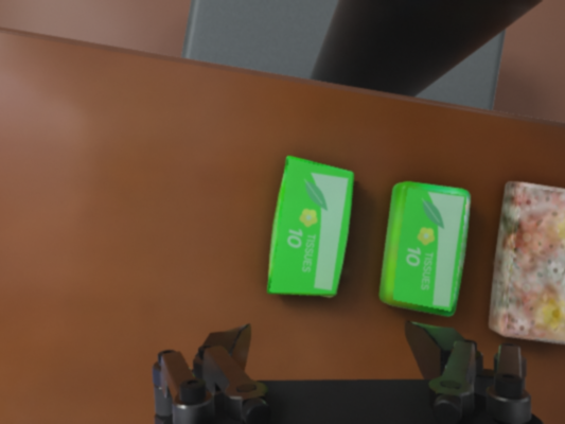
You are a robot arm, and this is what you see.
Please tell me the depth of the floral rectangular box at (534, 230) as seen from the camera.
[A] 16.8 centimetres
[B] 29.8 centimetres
B
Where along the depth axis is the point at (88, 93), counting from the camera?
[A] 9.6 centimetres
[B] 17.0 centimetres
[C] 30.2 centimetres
C
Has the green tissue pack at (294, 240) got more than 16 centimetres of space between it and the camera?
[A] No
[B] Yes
B
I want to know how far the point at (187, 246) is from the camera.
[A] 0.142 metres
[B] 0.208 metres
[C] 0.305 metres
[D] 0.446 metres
C
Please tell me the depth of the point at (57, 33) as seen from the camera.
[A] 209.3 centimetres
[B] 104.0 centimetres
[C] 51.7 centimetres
B
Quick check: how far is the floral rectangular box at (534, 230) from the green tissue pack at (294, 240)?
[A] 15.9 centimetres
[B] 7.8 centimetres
A
